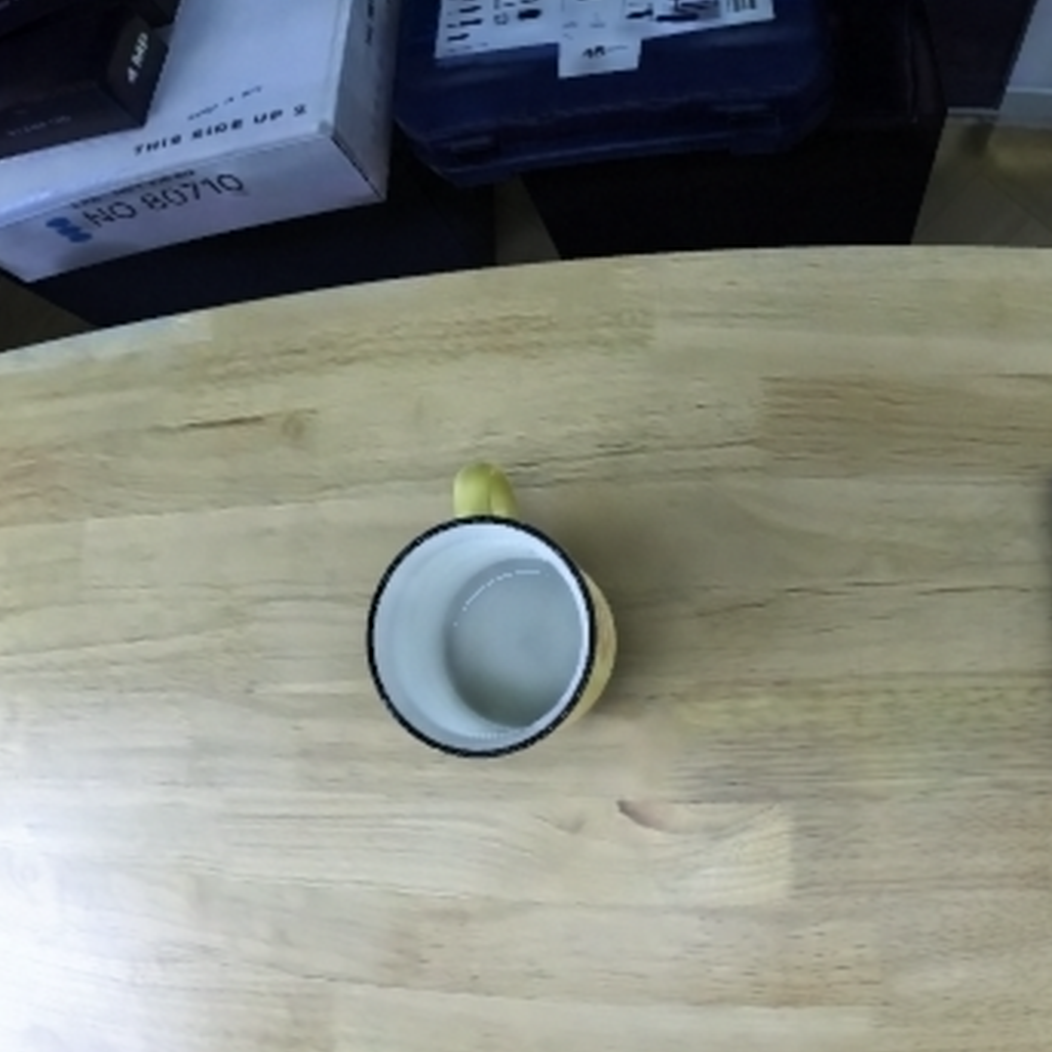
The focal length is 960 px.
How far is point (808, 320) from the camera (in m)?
0.452
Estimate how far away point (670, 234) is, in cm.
100.8
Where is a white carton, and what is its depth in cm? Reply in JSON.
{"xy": [234, 118], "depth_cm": 66.7}
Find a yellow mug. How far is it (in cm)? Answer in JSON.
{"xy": [516, 636], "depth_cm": 45.0}
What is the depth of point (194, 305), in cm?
110.4
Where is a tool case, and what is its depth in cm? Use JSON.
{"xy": [568, 65], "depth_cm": 71.0}
